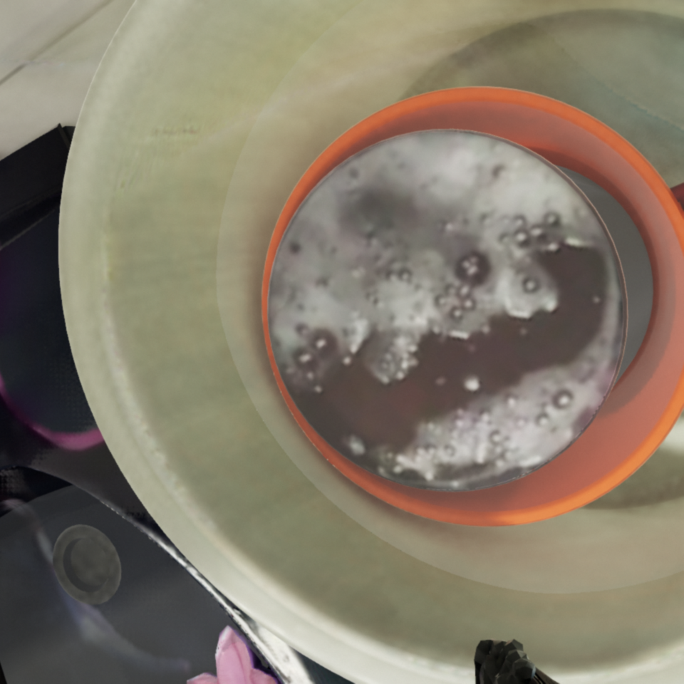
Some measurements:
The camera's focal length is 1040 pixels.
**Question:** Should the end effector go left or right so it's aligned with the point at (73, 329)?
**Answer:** Left

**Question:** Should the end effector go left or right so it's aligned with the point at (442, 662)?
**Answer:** Right

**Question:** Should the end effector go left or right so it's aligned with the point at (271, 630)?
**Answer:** Right

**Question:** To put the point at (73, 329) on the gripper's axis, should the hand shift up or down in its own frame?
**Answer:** Down

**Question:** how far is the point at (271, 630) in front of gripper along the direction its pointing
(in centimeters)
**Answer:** Approximately 16.7 cm

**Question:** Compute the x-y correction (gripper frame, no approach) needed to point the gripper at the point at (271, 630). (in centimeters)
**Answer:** Right 1.9 cm, then down 14.1 cm

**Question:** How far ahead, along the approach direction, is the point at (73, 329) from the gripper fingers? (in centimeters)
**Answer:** Approximately 21.8 cm

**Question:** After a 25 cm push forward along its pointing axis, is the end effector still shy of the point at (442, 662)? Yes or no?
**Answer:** No

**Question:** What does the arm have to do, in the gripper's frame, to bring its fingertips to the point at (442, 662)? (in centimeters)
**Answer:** Right 6.5 cm, then down 13.4 cm, then forward 14.7 cm

